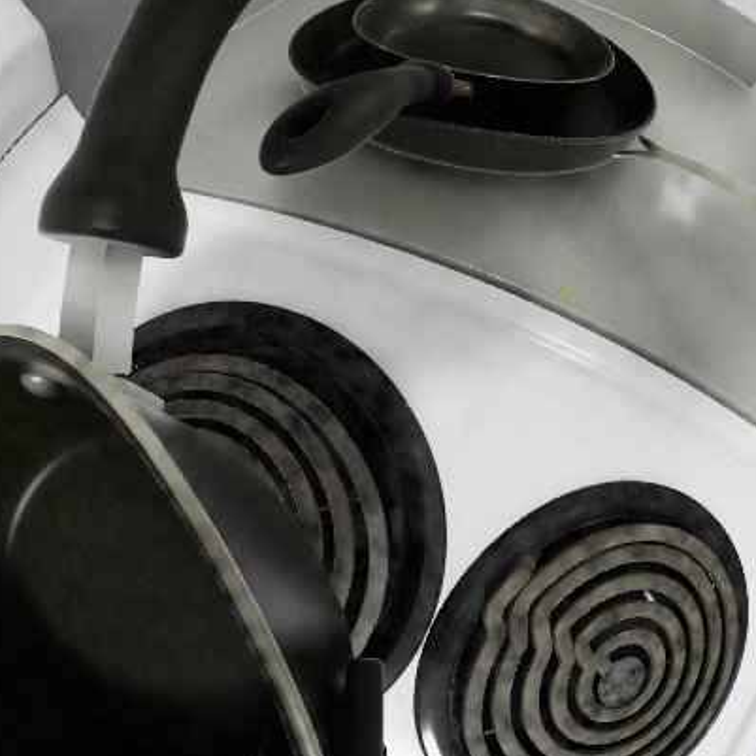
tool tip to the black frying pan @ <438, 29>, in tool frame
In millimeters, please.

Shift 60 mm to the right, 373 mm up and 206 mm forward.

